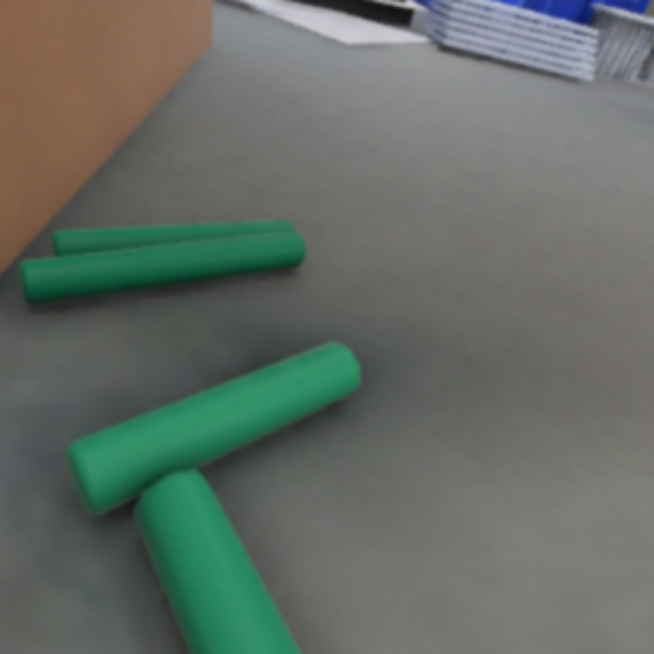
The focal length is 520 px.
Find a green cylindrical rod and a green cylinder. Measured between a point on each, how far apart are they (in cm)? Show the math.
Green cylindrical rod: pixel (257, 642), depth ≈ 6.5 cm
Green cylinder: pixel (262, 249), depth ≈ 14.5 cm
Offset across the image ≈ 6.1 cm
Depth offset = 14.5 − 6.5 = 8.0 cm
Distance = √(offset across the image² + depth offset²) = √(6.1² + 8.0²) = 10.1 cm
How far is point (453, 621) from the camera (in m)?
0.09
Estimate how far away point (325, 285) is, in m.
0.16
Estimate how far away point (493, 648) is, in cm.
8.3
